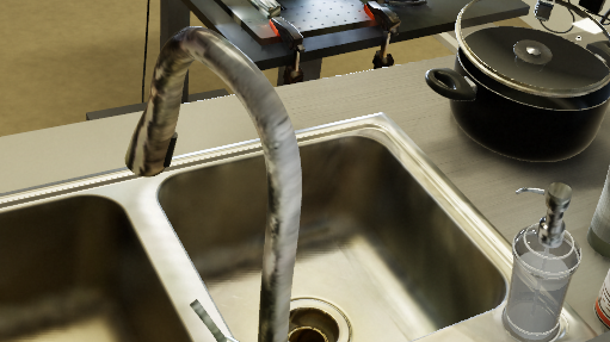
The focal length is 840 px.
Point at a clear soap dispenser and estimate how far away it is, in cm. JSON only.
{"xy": [527, 324], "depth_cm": 94.8}
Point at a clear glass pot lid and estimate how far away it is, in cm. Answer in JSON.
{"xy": [559, 55], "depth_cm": 127.6}
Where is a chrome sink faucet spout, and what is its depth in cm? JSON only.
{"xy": [161, 138], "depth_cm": 76.5}
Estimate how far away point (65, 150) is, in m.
1.110
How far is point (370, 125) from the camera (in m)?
1.268
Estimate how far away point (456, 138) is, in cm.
127.6
